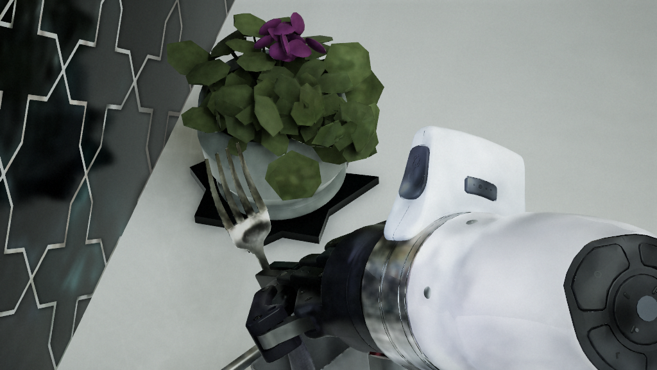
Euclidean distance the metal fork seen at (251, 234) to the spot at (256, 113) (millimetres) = 174
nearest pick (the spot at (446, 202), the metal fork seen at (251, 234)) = spot at (446, 202)
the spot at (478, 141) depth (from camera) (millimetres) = 852
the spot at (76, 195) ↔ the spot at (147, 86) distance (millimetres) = 152
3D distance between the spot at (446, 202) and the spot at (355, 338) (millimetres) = 100
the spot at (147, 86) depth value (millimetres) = 1300
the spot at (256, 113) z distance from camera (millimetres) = 1157
